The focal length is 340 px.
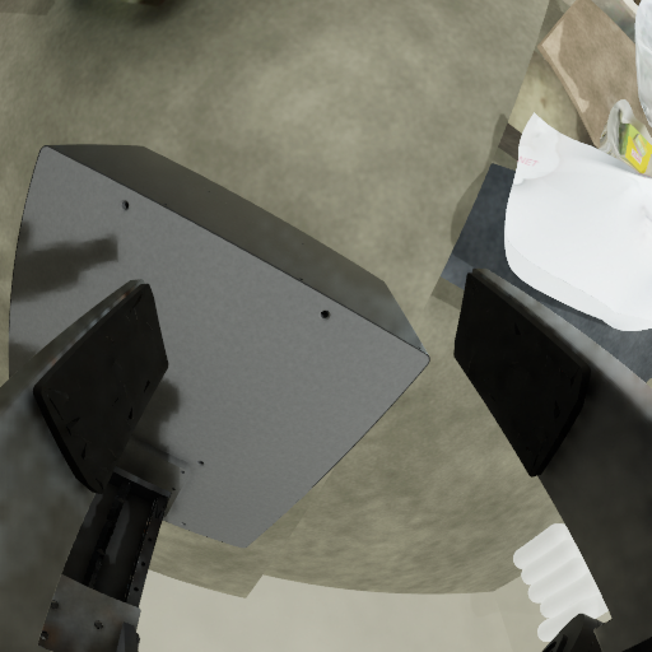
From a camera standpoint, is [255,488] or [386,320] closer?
[386,320]

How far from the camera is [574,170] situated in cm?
45.9

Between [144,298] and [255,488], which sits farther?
[255,488]

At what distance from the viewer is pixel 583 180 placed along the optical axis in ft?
1.457

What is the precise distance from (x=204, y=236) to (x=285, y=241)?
15.2 cm

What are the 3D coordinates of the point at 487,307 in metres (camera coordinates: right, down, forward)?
(0.035, -0.004, 0.068)

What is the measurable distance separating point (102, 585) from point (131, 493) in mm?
164

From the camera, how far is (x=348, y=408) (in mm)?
429

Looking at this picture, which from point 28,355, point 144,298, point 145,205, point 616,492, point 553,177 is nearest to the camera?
point 616,492

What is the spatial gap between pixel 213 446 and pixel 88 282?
0.282 meters

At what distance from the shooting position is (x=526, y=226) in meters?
0.521

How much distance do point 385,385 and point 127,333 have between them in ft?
1.242

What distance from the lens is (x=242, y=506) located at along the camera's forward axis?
0.524 metres

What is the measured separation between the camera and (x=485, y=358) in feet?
0.224

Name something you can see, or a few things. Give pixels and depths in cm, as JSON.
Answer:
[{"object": "yellow green box", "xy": [633, 158], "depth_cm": 50.8}, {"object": "white sack", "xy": [552, 214], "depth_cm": 48.8}]

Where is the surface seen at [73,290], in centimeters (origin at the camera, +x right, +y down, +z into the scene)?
(-31.0, -4.3, 33.5)

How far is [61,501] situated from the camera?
37 mm

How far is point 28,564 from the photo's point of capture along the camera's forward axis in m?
0.025
